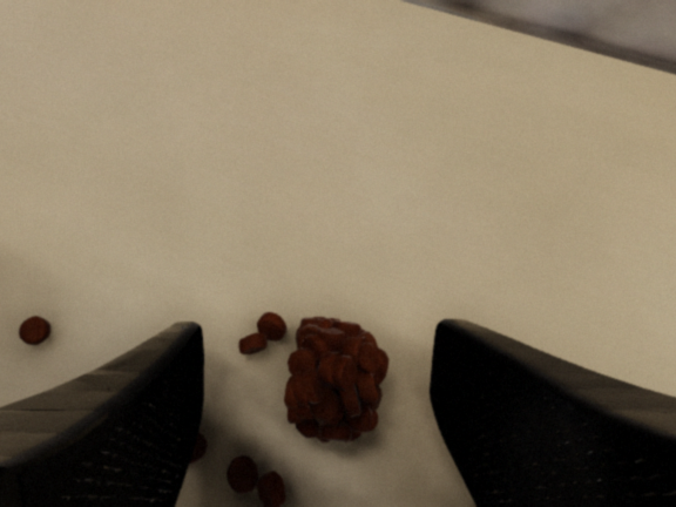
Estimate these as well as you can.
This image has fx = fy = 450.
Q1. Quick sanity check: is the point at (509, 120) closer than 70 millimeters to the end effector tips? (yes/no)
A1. No

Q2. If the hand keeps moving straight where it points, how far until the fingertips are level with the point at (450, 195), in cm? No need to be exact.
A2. The point at (450, 195) is 5 centimeters ahead.

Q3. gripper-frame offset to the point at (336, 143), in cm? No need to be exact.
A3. Shift 1 centimeter to the right, 5 centimeters up and 7 centimeters forward.

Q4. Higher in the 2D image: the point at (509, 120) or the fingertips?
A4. In the 2D image, the point at (509, 120) appears higher than the fingertips.

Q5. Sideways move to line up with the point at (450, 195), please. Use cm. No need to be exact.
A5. Just about 5 centimeters to the right.

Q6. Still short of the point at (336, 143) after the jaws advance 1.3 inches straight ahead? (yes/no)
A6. Yes

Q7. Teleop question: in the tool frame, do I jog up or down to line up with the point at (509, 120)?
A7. It's up in the gripper's frame.

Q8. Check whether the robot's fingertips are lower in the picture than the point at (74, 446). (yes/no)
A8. No.

